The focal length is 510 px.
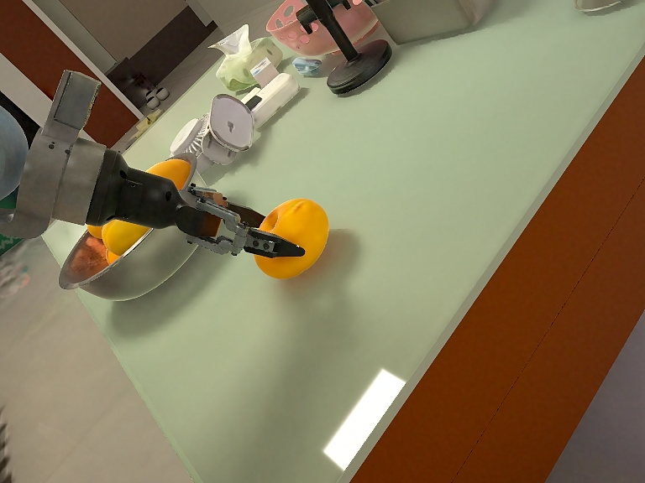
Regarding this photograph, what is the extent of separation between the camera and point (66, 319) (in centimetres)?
207.0

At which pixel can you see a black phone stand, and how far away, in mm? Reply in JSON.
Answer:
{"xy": [380, 54], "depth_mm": 769}

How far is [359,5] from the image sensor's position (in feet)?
2.700

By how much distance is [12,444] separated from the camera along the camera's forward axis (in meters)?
1.603

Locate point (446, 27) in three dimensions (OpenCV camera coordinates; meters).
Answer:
(0.171, -0.297, 0.708)

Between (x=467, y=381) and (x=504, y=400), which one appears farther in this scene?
(x=504, y=400)

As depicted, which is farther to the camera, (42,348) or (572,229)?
(42,348)

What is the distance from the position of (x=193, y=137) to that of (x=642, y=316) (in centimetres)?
75.7

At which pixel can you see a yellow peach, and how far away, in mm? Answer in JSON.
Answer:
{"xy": [306, 217], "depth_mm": 496}

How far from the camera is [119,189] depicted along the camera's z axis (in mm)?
438

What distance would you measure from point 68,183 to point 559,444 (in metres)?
0.584

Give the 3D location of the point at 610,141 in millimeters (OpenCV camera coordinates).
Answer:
(304, -106, 540)

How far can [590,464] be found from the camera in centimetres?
62.1

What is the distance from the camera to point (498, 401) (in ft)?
1.668

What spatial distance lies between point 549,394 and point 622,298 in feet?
0.523

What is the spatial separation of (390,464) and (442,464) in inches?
2.67

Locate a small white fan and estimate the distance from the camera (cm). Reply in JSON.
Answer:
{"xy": [231, 133], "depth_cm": 85.0}

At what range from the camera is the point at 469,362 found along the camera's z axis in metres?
0.473

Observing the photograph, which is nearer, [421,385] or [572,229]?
[421,385]

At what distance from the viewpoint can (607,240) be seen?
0.572m
